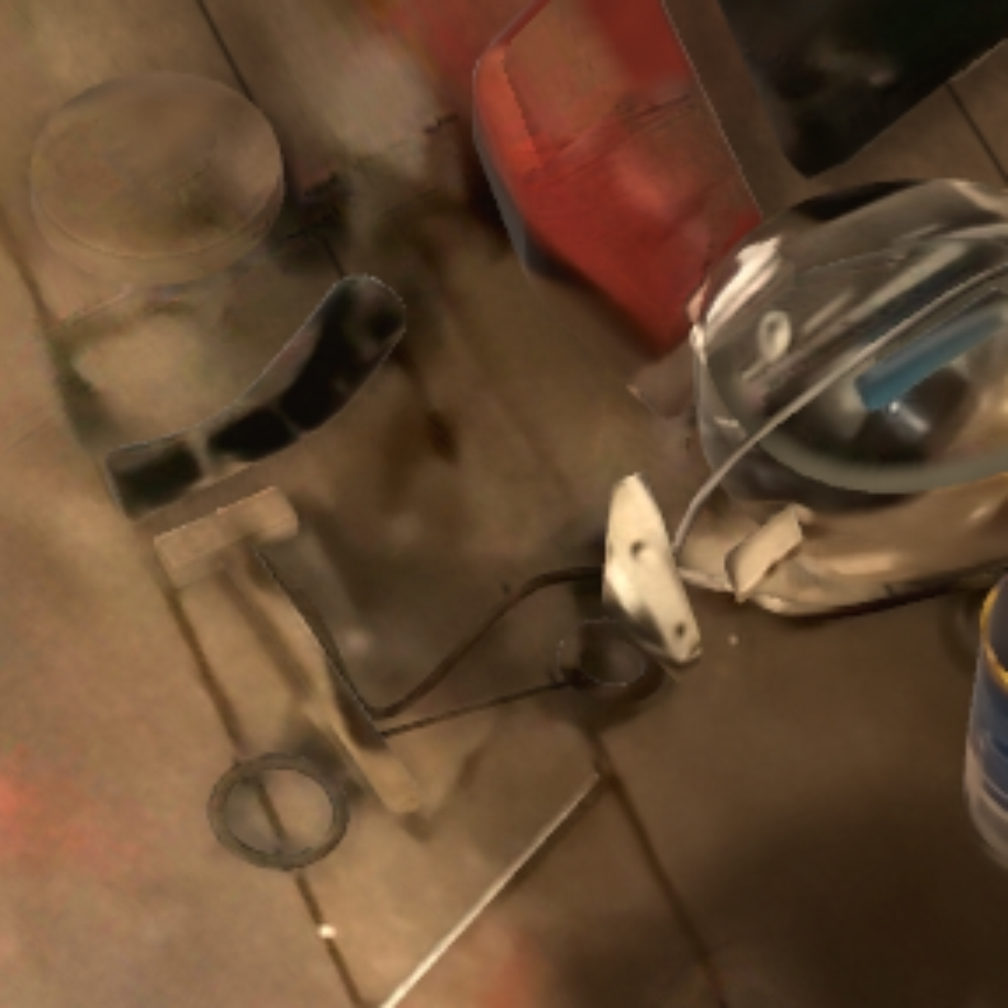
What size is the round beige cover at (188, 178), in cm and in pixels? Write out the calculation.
Real span ≈ 12.0 cm
Edges: (32, 178), (283, 178)
Span in the image = 283 - 32 = 251 px
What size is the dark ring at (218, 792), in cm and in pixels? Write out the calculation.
Real span ≈ 6.3 cm
Edges: (217, 780), (339, 841)
Span in the image = √((339 - 217)² + (841 - 780)²) = 136 px
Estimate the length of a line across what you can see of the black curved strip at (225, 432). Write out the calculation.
Real span ≈ 17.2 cm
Edges: (119, 512), (401, 301)
Span in the image = √((401 - 119)² + (512 - 301)²) = 352 px
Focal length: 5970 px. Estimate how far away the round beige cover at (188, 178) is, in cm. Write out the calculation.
Distance = focal length · real span / span in the image = 5970 · 12.0 / 251 = 285.4 cm
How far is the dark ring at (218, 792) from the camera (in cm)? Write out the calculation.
Distance = focal length · real span / span in the image = 5970 · 6.3 / 136 = 276.6 cm
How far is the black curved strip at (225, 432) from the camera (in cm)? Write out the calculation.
Distance = focal length · real span / span in the image = 5970 · 17.2 / 352 = 291.7 cm
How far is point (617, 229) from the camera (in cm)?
277.2
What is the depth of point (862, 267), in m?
2.738
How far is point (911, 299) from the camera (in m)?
2.722
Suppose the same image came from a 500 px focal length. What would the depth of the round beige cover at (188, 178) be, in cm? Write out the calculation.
Distance = focal length · real span / span in the image = 500 · 12.0 / 251 = 23.9 cm
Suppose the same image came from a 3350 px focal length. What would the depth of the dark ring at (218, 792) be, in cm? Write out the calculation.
Distance = focal length · real span / span in the image = 3350 · 6.3 / 136 = 155.2 cm
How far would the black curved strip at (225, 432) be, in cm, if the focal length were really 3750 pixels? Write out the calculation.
Distance = focal length · real span / span in the image = 3750 · 17.2 / 352 = 183.2 cm
